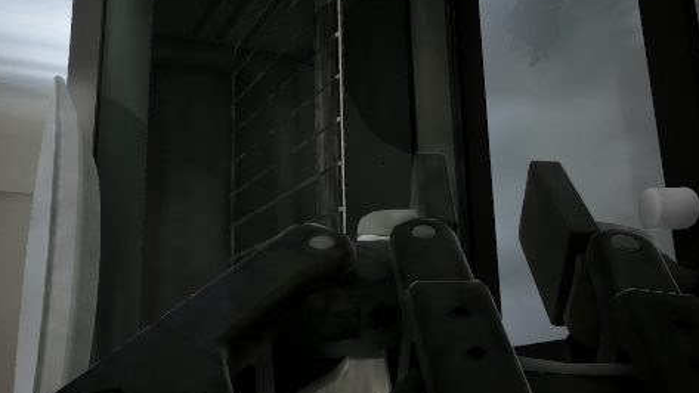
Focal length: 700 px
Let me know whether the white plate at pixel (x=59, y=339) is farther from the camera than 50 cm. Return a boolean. False
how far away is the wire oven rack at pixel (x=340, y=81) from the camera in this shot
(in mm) Looks like 372 mm.
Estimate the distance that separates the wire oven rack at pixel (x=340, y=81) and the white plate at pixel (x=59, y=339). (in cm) About 20.1 cm, straight-line.
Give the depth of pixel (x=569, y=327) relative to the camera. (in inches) About 5.2 in from the camera.
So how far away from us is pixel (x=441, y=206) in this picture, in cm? It's roughly 14.0 cm from the lens.
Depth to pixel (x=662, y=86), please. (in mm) Approximately 219 mm.
